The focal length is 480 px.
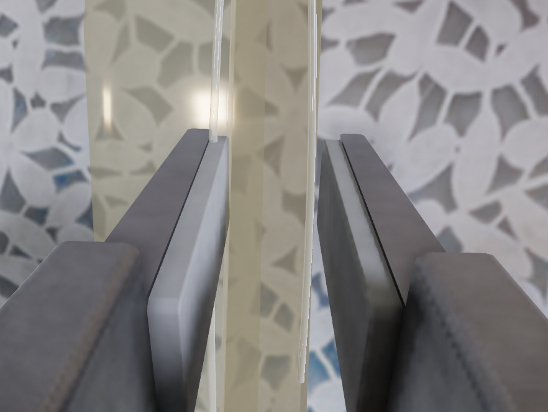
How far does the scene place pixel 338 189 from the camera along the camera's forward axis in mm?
66

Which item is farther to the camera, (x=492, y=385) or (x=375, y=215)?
(x=375, y=215)

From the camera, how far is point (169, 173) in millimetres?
67

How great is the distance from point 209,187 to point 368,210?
0.02 m

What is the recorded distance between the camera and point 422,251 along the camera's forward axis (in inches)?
1.99

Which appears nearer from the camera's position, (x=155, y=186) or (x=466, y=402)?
(x=466, y=402)

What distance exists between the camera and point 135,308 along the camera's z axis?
39 millimetres

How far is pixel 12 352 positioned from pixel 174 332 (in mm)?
17

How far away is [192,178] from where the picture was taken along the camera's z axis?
0.07 meters

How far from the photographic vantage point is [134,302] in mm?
39

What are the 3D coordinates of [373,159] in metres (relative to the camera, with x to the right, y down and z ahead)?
(0.016, -0.007, 0.075)

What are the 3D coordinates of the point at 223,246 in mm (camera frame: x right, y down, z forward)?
(-9, 7, 82)

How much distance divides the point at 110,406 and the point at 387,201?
0.133 ft

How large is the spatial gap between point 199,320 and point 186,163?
26 millimetres

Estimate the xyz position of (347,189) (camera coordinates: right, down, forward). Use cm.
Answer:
(1.0, -0.2, 6.6)

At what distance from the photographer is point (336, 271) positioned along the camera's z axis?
0.211ft

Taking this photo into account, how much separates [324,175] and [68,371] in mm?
60

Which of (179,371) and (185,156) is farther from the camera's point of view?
(185,156)

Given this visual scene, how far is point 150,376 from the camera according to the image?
0.147ft

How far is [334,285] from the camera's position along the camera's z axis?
6.6 centimetres

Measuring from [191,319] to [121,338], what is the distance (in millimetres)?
14
